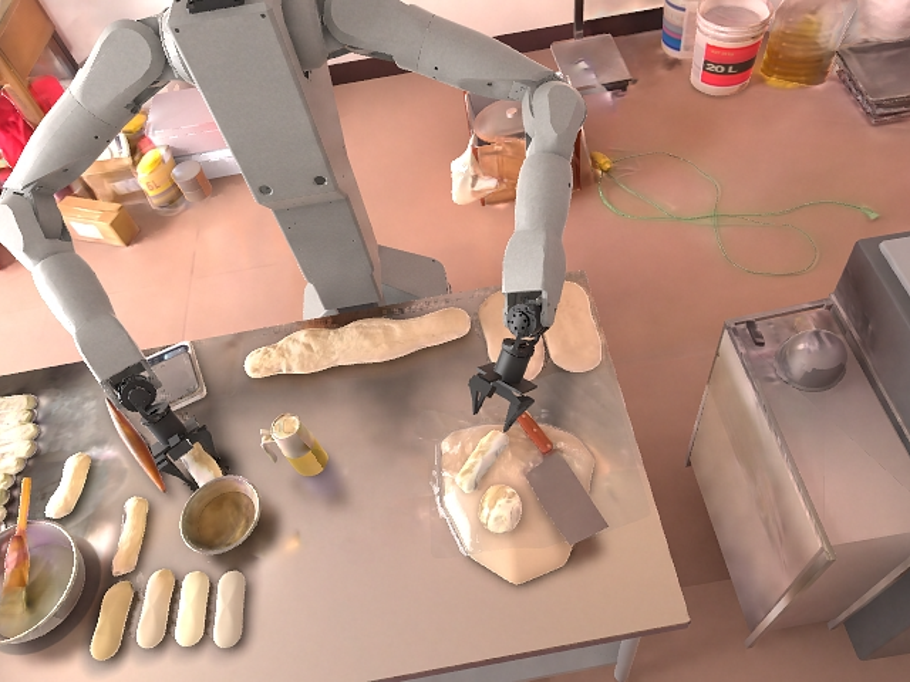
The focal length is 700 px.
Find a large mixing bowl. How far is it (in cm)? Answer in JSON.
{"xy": [47, 550], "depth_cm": 140.4}
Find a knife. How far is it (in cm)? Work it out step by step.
Pixel: (550, 490)
Edges: (533, 491), (570, 466)
Apparent span = sqrt((570 - 533)**2 + (491 - 466)**2) = 45 px
Actual span ~ 8.6 cm
Depth = focal length * actual span / apparent span = 700 * 8.6 / 45 = 133.8 cm
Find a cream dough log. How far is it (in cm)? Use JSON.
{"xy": [155, 608], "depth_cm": 130.1}
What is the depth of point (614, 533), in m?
1.324
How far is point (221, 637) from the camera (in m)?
1.262
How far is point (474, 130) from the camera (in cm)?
285.3
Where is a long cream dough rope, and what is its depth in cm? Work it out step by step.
Pixel: (339, 343)
Edges: (246, 360), (470, 325)
Apparent span = sqrt((470 - 246)**2 + (360 - 325)**2) = 227 px
Actual span ~ 52.2 cm
Depth = focal length * actual span / apparent span = 700 * 52.2 / 227 = 161.0 cm
